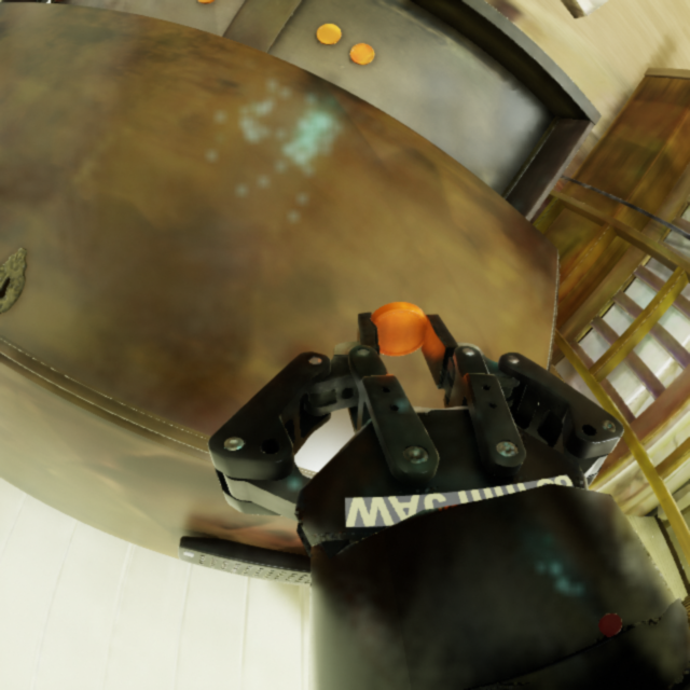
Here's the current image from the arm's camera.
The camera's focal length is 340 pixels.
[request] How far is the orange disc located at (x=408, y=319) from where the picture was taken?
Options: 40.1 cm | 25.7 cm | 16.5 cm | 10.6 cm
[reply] 16.5 cm
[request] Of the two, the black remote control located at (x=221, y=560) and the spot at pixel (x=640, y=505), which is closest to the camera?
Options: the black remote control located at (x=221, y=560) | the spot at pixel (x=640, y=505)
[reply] the black remote control located at (x=221, y=560)
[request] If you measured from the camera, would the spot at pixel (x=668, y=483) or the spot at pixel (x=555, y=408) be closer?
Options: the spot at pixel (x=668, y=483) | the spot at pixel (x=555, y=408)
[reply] the spot at pixel (x=555, y=408)
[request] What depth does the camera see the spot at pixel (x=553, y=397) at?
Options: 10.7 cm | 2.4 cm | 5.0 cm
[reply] 10.7 cm
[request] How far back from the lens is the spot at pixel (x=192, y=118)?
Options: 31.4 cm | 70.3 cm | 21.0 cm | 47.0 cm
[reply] 21.0 cm
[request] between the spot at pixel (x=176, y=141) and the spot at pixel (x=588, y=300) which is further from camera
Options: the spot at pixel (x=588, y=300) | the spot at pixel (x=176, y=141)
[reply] the spot at pixel (x=588, y=300)
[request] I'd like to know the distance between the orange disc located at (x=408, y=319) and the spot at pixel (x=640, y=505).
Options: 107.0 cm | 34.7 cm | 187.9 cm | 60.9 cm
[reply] 187.9 cm
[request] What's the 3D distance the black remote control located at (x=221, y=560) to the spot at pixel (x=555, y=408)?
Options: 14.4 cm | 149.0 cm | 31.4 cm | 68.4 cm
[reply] 31.4 cm
